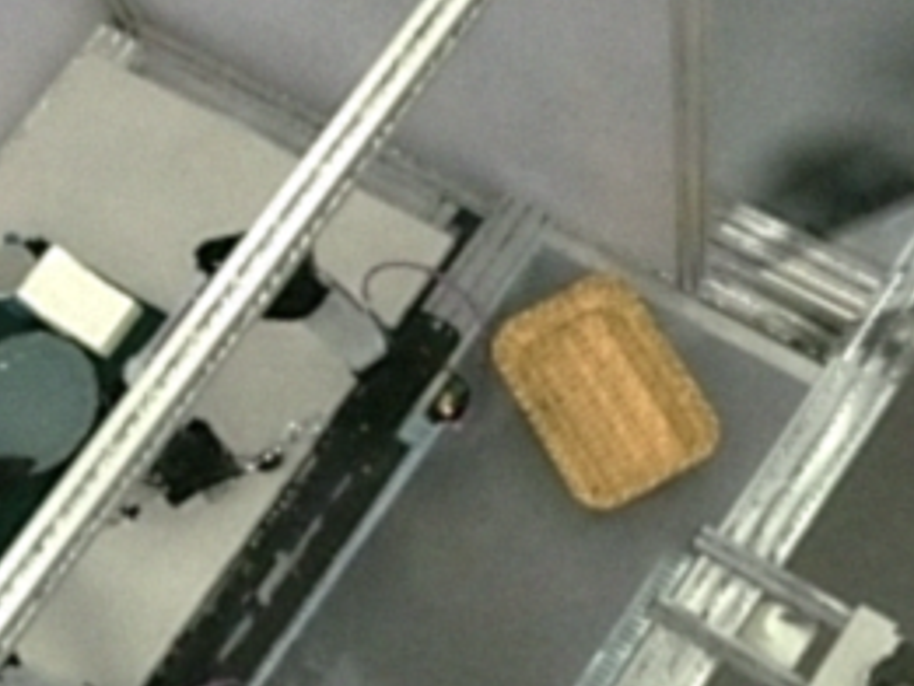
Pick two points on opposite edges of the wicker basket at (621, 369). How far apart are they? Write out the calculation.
Real size ≈ 20.5 cm
Edges: (536, 431), (672, 350)
Size in the image = √((672 − 536)² + (431 − 350)²) = 158 px
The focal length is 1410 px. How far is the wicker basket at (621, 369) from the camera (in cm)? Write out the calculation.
Depth = focal length × real size / size in the image = 1410 × 20.5 / 158 = 182.9 cm
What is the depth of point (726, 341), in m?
1.864
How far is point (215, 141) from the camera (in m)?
2.118
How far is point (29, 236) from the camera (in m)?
2.131
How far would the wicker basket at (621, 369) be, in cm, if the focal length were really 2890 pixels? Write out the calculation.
Depth = focal length × real size / size in the image = 2890 × 20.5 / 158 = 375.0 cm
